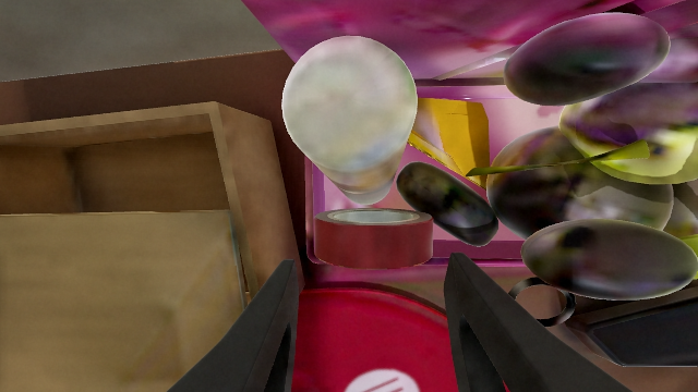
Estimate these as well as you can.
Relative to my fingers, point [665, 171] is on my right.
The gap between the jaw tips and point [641, 82] is about 3 inches.
Point [665, 143] is located 3 inches from the end effector's fingertips.
